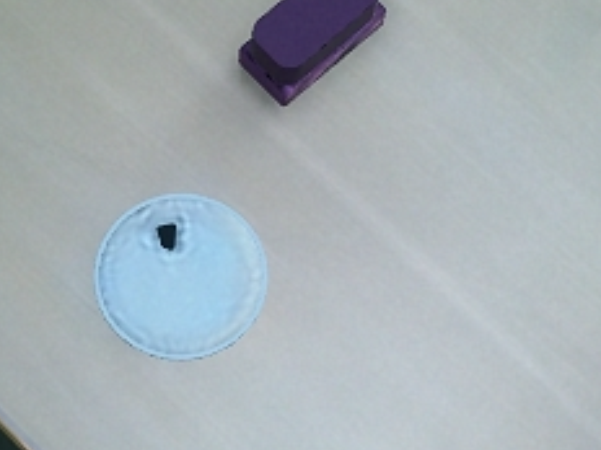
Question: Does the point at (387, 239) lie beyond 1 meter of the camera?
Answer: No

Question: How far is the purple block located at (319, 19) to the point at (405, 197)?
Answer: Approx. 0.089 meters

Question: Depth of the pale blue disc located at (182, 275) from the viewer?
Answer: Approx. 0.746 meters

